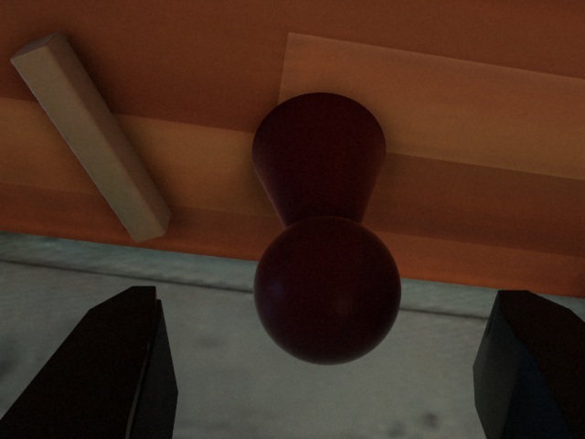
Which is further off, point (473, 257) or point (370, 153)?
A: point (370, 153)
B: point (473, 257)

B

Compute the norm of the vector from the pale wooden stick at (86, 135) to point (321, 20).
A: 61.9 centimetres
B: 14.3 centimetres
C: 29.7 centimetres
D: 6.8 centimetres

D

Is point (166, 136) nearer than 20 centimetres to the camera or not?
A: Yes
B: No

A

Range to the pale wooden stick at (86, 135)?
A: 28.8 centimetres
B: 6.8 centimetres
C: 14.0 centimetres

C

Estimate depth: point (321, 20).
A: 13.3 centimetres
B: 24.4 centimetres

A

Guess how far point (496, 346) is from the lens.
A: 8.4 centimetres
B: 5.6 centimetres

A

